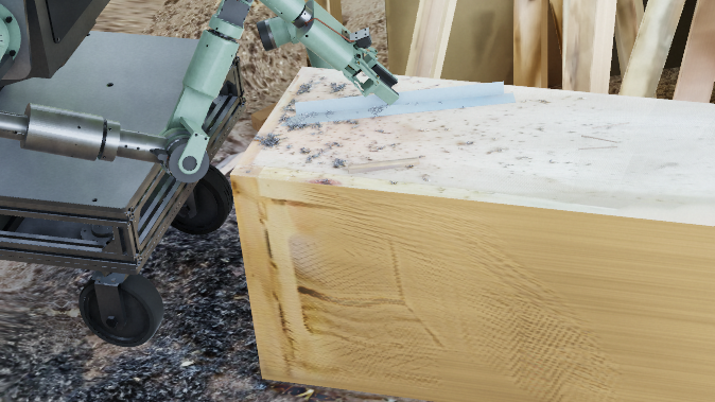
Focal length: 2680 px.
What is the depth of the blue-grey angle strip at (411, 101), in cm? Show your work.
Real size ≈ 34.9 cm
Endpoints: (296, 113), (503, 92)
Apparent size = √((503 - 296)² + (113 - 92)²) = 208 px
Distance from the camera = focal length · real size / apparent size = 2680 · 34.9 / 208 = 449.7 cm
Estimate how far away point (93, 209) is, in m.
4.438
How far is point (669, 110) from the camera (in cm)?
438.2
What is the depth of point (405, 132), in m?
4.420
